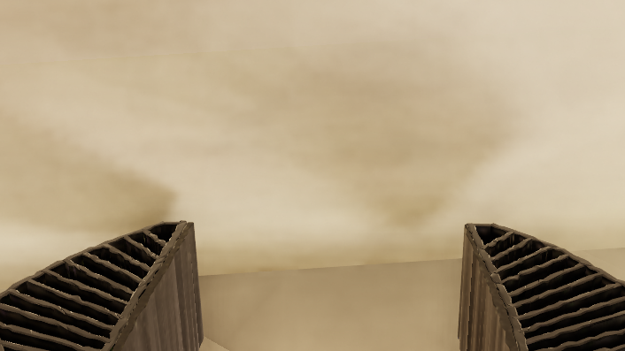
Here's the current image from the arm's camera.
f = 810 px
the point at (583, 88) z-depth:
13.3 cm
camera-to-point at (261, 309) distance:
19.5 cm
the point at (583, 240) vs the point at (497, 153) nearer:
the point at (497, 153)
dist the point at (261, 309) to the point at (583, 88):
9.7 cm
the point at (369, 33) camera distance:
11.8 cm
